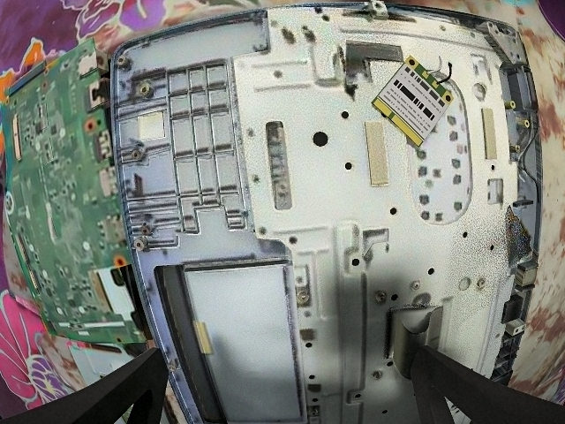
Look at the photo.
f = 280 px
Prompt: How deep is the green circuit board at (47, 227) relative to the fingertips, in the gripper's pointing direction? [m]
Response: Roughly 0.05 m

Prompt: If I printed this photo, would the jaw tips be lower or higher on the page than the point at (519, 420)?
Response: Higher

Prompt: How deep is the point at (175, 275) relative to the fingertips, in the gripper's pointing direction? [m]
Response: Roughly 0.05 m

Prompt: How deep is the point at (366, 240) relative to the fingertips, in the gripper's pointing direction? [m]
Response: Roughly 0.04 m

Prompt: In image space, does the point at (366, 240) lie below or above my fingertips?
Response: Above

